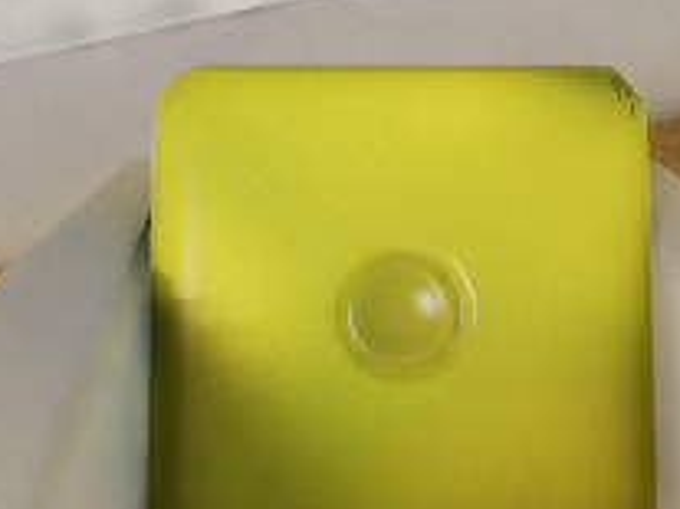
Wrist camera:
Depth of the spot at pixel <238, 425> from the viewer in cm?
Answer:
8.0
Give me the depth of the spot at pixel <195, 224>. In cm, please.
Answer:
8.0
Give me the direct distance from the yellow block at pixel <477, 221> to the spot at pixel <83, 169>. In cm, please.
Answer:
20.8
